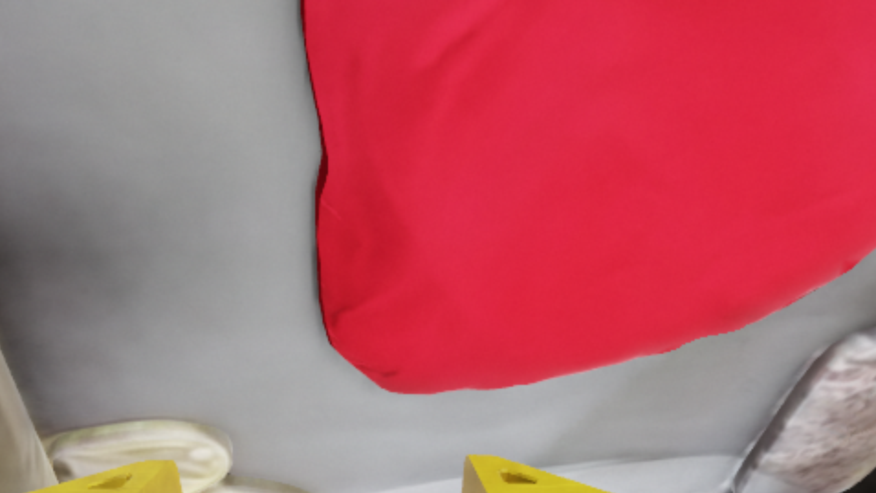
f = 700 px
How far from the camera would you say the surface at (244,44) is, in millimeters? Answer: 201 mm
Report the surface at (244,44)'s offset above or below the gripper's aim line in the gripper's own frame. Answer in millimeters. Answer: up by 56 mm
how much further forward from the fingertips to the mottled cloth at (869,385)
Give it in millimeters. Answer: 199 mm
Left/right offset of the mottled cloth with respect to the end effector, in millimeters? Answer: right by 261 mm
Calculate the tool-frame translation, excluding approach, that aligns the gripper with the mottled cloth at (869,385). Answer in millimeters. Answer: right by 261 mm / down by 119 mm
